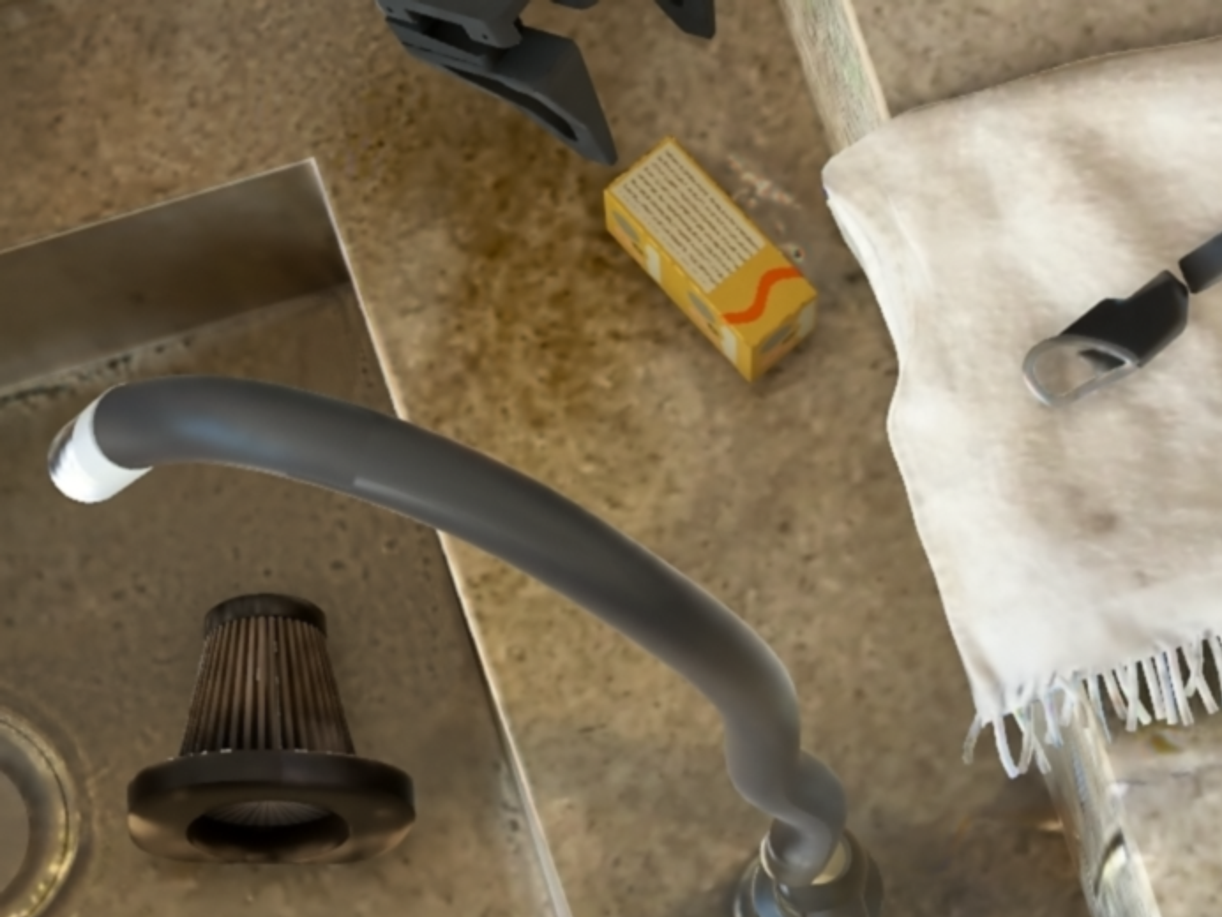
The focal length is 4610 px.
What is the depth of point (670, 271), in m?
1.62
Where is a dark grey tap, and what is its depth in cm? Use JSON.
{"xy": [486, 513], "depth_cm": 113.5}
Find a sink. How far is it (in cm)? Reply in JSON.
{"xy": [200, 269], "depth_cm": 172.3}
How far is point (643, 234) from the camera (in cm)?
161.1
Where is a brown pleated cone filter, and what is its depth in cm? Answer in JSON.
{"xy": [272, 735], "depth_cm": 168.1}
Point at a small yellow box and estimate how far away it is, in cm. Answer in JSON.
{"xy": [689, 262], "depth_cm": 160.8}
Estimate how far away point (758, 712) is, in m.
1.26
